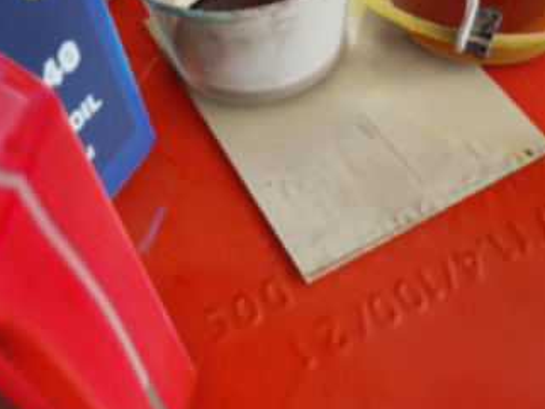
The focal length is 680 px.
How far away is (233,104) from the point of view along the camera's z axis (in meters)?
0.345

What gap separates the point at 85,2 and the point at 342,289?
0.150 m

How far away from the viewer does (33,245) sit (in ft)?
0.447

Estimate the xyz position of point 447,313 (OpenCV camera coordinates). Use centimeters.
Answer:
(6.8, 4.2, 26.5)

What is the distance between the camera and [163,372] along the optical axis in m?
0.219

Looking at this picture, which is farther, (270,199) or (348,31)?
(348,31)

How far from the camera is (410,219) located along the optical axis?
0.290m

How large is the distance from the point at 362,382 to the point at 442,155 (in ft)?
0.373

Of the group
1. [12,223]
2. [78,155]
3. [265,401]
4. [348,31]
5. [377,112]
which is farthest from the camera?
[348,31]

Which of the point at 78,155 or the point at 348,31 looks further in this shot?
the point at 348,31

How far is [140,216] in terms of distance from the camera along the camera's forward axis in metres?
0.312

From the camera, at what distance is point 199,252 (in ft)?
0.971

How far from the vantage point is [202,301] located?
0.281 metres

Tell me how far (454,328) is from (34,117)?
0.597 feet

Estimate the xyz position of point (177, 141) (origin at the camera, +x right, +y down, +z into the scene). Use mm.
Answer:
(-47, -31, 337)

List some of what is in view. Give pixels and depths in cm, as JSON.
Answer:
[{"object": "beige square sheet", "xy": [347, 182], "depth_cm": 30.6}]

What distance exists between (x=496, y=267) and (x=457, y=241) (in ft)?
0.062

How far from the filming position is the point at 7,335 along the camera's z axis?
13.2 centimetres
